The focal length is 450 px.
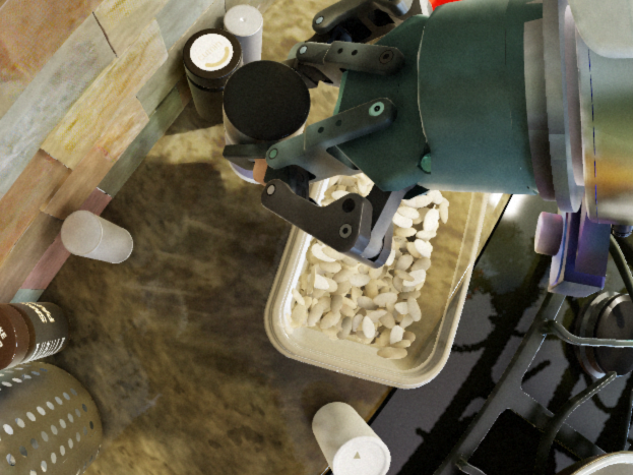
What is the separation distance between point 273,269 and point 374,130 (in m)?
0.21

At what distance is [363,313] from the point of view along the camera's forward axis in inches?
13.75

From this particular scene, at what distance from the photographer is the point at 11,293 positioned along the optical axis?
0.28m

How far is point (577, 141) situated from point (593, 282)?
0.280 feet

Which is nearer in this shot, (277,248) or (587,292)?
(587,292)

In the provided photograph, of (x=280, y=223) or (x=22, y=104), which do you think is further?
(x=280, y=223)

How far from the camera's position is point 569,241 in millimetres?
184

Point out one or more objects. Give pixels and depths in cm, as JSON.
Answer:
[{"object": "small shaker", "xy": [79, 238], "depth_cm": 26.8}]

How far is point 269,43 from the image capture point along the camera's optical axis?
38.8 cm

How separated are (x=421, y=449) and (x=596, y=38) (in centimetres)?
35.9

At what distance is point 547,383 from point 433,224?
206 millimetres

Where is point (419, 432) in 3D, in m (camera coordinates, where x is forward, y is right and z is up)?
(0.368, 0.093, -0.170)

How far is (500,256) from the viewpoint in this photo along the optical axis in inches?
15.58

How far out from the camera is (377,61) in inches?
6.98

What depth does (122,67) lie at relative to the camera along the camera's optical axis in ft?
0.76

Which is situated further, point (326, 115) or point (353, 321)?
point (326, 115)

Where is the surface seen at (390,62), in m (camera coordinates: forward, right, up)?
(0.173, 0.031, 0.069)

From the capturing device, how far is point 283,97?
0.22 m
